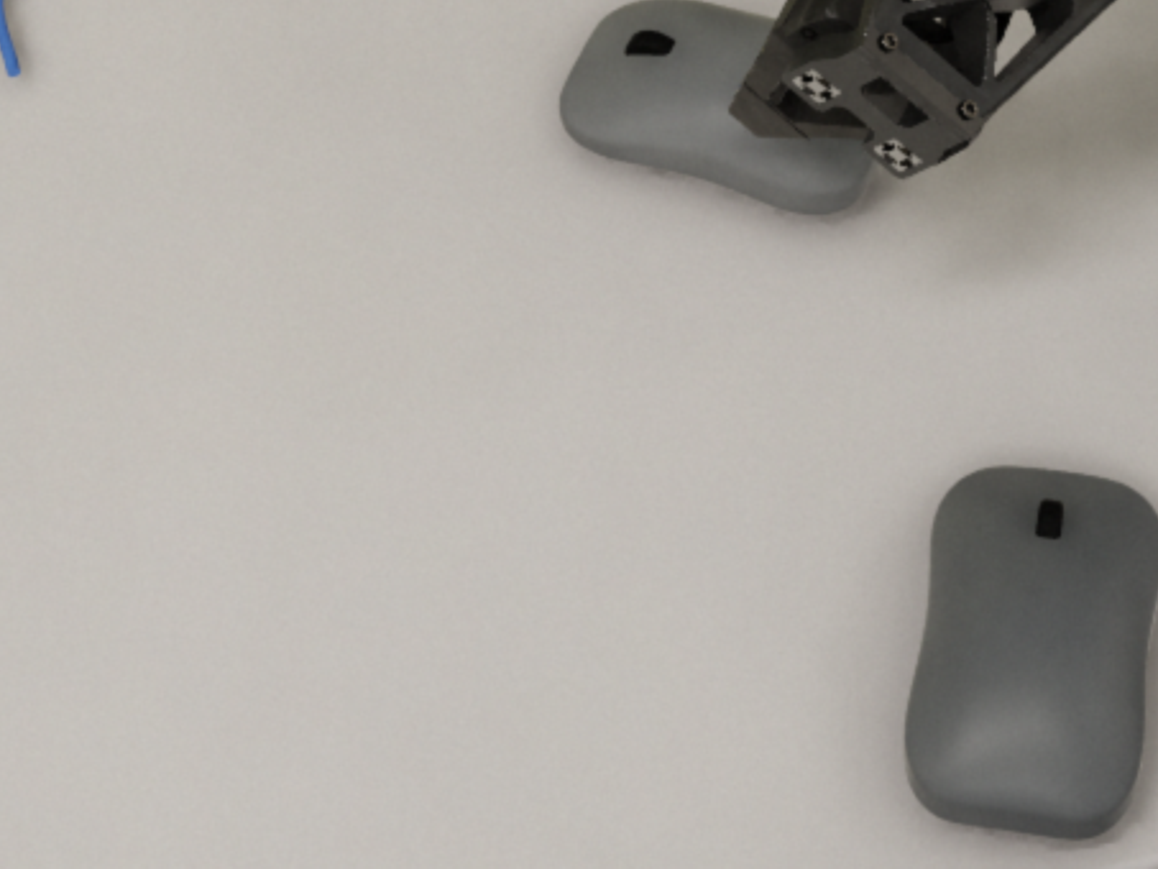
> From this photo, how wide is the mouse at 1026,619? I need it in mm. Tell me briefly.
61mm, roughly.
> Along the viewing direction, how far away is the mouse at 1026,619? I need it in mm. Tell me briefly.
Maybe 1156mm.
